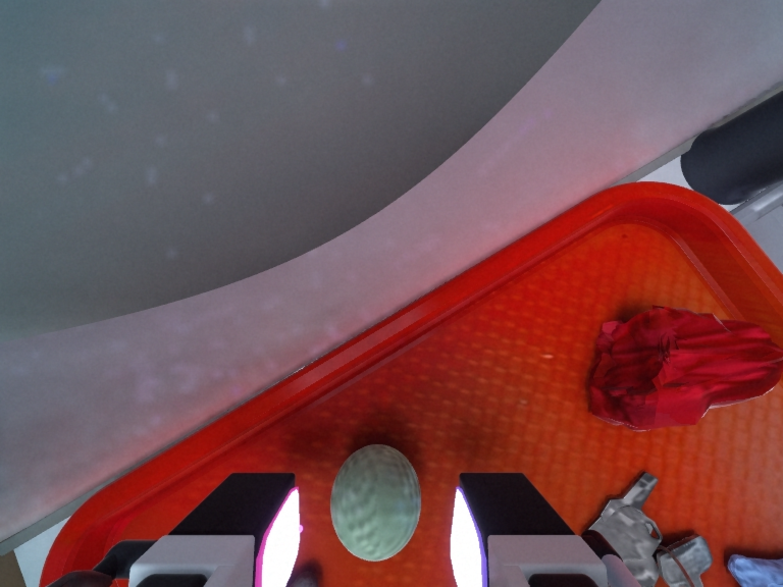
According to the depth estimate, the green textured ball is 4 inches from the camera.
